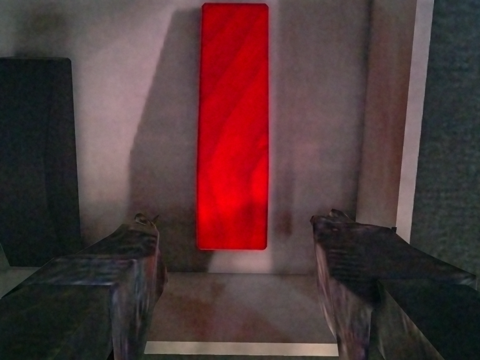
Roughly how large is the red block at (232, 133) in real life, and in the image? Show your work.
True span ~ 5.0 cm
Opposite edges: (232, 2), (232, 249)
Span in the image = 249 - 2 = 247 px
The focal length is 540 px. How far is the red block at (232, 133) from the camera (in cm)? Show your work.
Depth = focal length * true span / span in the image = 540 * 5.0 / 247 = 10.9 cm
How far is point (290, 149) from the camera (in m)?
0.13
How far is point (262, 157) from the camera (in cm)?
10.4
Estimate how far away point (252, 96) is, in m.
0.11
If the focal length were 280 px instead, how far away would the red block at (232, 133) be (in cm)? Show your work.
Depth = focal length * true span / span in the image = 280 * 5.0 / 247 = 5.7 cm
